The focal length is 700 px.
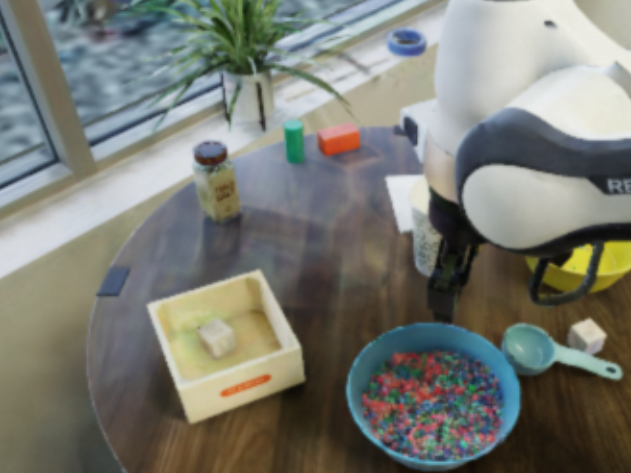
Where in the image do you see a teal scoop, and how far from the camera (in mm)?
(537, 356), 779 mm

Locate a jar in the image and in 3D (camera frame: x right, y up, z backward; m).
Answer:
[218, 208], at (-0.128, 0.035, -0.979)

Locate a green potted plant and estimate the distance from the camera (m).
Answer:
(254, 104), 1.492 m

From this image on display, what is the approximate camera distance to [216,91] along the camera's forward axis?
160.3 centimetres

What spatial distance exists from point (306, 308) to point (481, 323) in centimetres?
21.8

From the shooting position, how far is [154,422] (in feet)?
2.482

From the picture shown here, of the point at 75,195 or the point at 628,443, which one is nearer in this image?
the point at 628,443

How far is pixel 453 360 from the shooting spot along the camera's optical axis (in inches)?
29.17

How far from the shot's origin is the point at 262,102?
1.488 m

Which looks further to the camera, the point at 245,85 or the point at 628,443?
the point at 245,85

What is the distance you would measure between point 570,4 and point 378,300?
0.476 meters

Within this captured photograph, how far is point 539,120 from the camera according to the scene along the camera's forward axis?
413mm

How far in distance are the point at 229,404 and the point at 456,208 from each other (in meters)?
0.339

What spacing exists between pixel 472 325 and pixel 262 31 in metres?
0.786

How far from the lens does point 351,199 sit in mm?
1028

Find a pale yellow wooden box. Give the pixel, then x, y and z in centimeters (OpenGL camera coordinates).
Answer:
[256,373], at (-6.0, -14.6, -73.9)

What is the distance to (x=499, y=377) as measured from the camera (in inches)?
27.88

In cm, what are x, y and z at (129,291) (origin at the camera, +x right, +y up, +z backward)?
(-22.9, -7.1, -90.9)

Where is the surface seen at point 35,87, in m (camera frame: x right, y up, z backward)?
(-0.473, 0.251, -1.301)

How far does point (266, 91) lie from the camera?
1489 millimetres

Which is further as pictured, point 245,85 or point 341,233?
point 245,85
